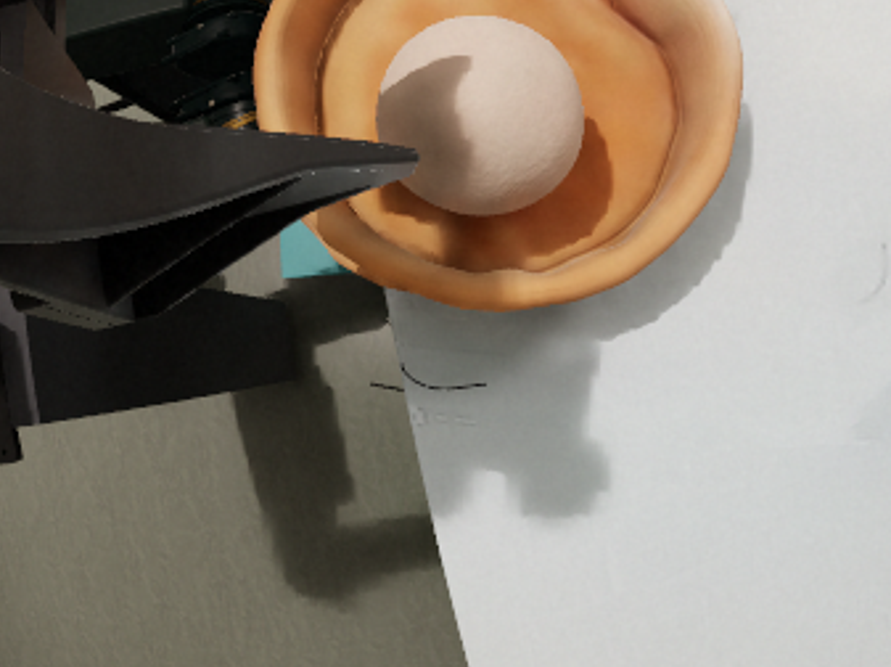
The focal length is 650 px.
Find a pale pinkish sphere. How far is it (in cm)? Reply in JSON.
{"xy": [487, 91], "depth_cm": 23.0}
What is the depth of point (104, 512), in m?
1.057
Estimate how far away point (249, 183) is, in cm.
10.6
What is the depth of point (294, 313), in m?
1.103
